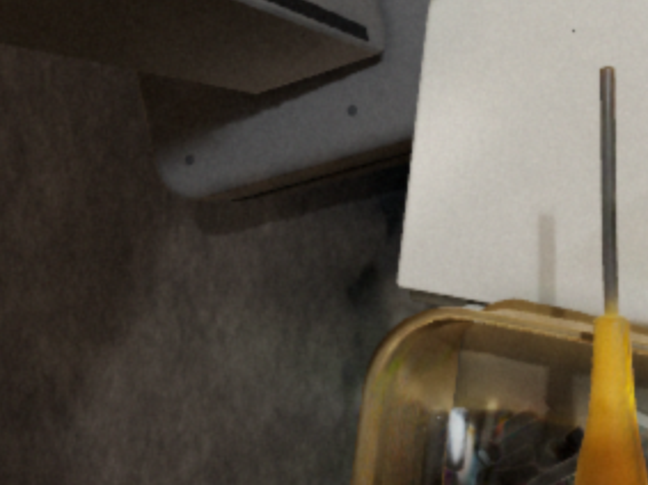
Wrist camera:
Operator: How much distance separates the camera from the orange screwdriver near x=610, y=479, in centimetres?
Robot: 16.6 centimetres
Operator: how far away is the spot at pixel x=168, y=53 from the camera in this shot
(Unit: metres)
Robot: 0.670 metres
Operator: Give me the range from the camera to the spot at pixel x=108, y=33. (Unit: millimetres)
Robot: 597 millimetres
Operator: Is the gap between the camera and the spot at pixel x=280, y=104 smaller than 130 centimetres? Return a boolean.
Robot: true
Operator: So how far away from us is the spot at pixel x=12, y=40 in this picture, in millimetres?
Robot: 578 millimetres
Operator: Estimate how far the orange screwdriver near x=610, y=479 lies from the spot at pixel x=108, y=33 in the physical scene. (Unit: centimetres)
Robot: 52.4 centimetres
